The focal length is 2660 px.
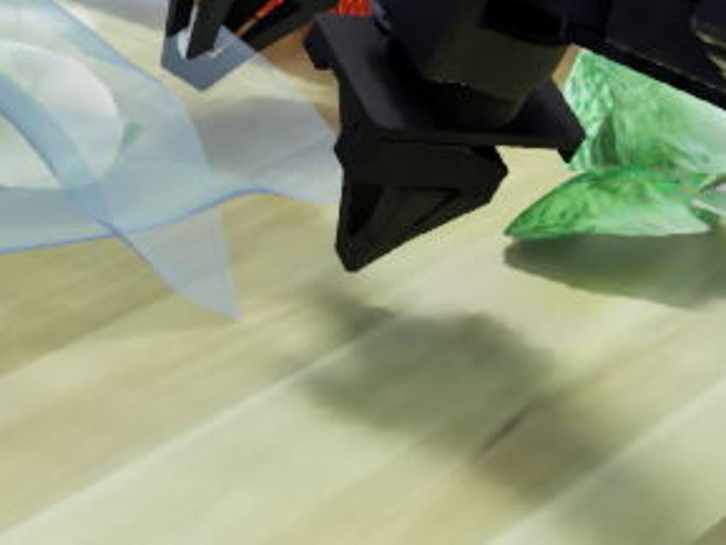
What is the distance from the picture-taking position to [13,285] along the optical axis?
1094 millimetres

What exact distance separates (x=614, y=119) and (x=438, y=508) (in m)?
0.243

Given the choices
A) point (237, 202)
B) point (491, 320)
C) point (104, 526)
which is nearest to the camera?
point (104, 526)

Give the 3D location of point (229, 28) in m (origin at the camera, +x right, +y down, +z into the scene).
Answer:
(-0.063, -0.115, 1.259)

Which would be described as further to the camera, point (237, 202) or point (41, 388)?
point (237, 202)

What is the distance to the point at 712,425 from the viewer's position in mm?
1013

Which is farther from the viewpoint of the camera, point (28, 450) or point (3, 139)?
point (3, 139)

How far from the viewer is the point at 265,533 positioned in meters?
0.913

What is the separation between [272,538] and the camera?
0.910 m

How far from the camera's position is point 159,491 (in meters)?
0.937

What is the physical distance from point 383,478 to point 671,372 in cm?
15.6

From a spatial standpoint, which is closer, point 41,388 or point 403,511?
point 403,511

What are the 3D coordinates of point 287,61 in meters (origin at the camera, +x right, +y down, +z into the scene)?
(-0.039, -0.109, 1.377)

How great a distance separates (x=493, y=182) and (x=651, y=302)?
0.124m

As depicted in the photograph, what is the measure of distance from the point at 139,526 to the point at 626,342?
255 mm

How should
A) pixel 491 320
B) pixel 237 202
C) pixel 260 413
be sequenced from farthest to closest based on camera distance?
pixel 237 202
pixel 491 320
pixel 260 413

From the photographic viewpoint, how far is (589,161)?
115.7cm

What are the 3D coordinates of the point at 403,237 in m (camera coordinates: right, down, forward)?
(0.016, -0.014, 1.053)

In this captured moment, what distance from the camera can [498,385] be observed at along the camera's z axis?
1034 mm

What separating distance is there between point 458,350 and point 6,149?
224mm

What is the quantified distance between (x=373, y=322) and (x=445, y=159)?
0.322ft

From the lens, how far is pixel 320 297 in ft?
3.613

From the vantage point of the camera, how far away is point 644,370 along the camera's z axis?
1055 mm
